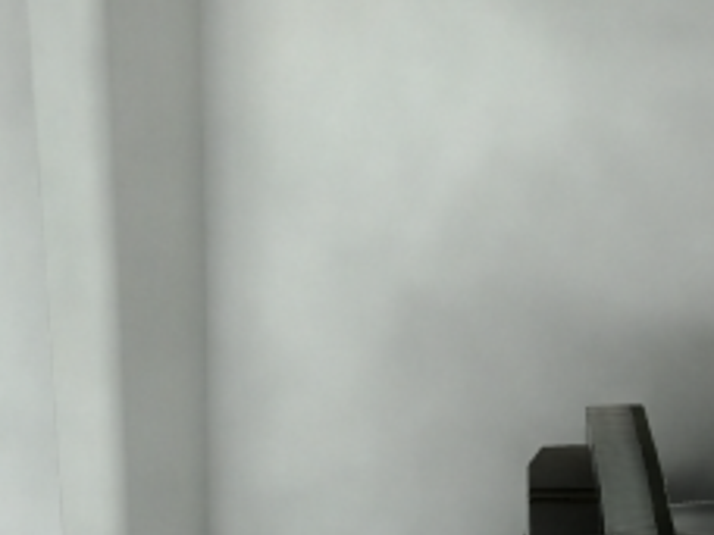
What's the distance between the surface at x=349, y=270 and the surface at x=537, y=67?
~0.045 meters
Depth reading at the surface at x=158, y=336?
~0.221 meters
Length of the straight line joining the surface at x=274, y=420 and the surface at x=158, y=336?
~0.026 meters
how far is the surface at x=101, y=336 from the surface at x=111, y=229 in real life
~0.017 meters
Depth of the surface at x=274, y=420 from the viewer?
~0.234 meters
